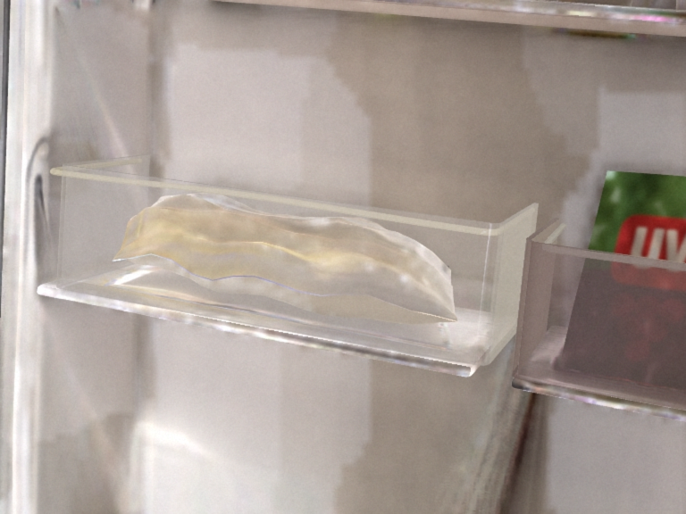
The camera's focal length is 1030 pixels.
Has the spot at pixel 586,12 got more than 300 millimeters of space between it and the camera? Yes.
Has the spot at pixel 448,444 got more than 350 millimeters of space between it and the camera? Yes.
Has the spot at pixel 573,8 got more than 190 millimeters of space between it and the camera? Yes.
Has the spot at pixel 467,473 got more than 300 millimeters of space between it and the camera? Yes.
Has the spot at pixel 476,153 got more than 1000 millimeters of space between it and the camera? No.
